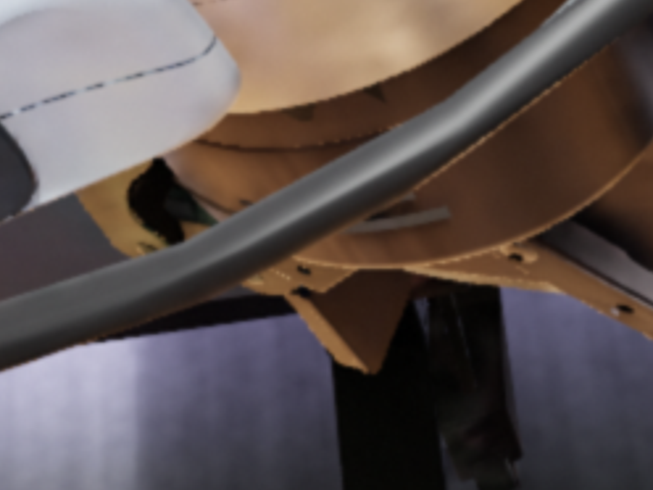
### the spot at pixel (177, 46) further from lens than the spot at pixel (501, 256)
no

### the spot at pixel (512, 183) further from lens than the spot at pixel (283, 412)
no

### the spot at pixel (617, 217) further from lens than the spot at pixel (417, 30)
yes

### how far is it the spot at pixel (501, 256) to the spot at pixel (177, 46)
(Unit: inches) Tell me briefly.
About 4.3 in.

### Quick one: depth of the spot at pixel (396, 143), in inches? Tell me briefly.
It's about 7.0 in away.

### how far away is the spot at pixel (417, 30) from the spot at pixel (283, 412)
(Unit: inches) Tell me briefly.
56.9 in or so.

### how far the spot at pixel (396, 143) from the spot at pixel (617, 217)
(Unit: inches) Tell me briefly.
Best guess: 5.4 in.

